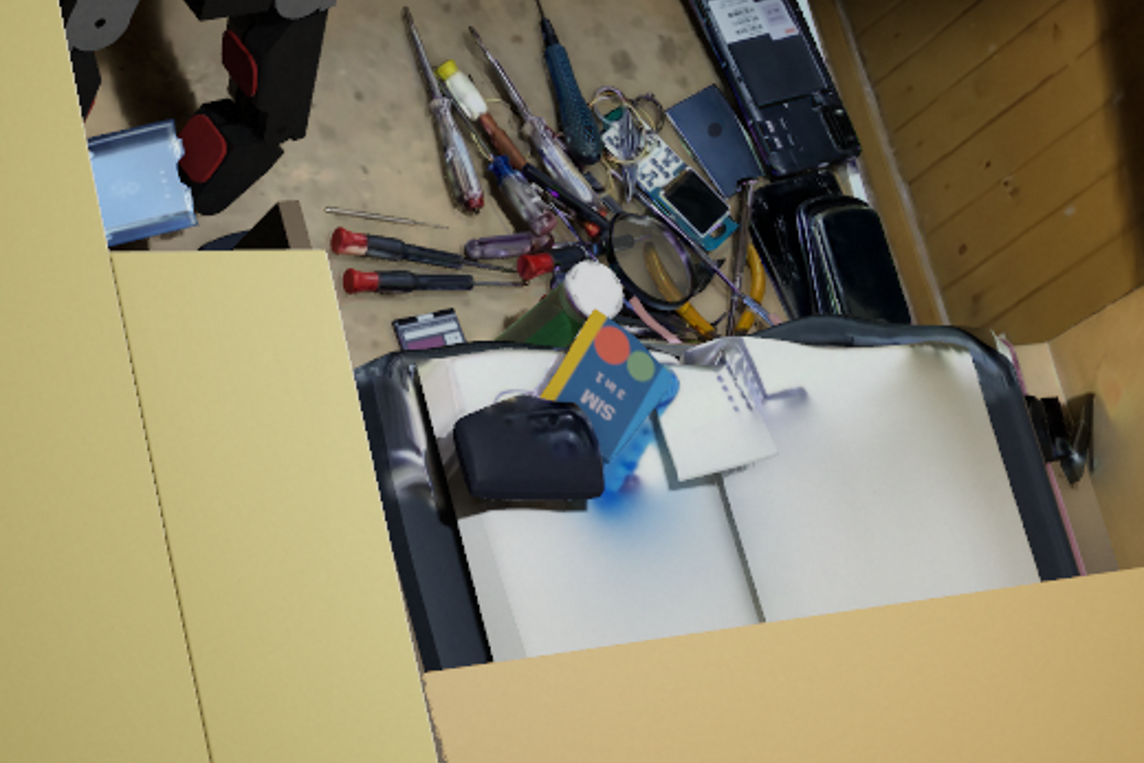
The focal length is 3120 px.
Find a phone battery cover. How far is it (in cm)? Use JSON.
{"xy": [729, 155], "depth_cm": 195.4}
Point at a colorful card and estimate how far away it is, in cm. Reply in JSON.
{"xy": [621, 370], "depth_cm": 161.5}
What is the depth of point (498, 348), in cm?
163.2
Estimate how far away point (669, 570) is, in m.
1.61
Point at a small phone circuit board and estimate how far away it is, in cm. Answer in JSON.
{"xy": [667, 185], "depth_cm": 191.4}
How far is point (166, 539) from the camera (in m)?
1.18
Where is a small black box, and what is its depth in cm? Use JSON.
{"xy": [526, 458], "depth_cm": 156.2}
